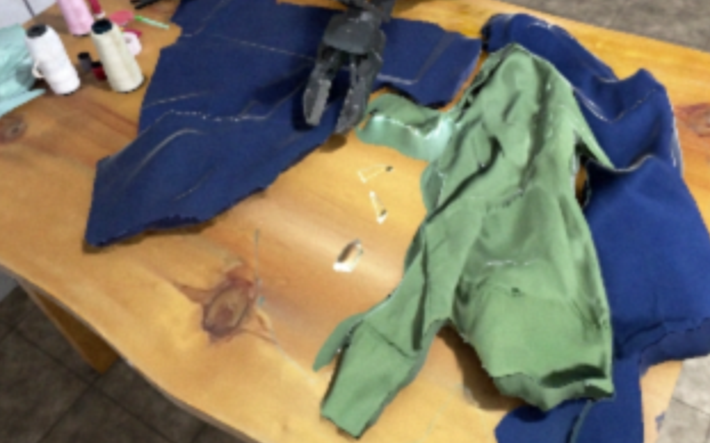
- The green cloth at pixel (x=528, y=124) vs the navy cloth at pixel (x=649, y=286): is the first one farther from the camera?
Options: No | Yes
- Yes
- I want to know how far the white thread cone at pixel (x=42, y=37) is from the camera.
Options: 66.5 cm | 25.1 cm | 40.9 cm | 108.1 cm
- 108.1 cm
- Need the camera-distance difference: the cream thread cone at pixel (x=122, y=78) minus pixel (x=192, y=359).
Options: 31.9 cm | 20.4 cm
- 31.9 cm
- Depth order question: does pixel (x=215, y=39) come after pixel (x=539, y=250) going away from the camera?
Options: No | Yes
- Yes
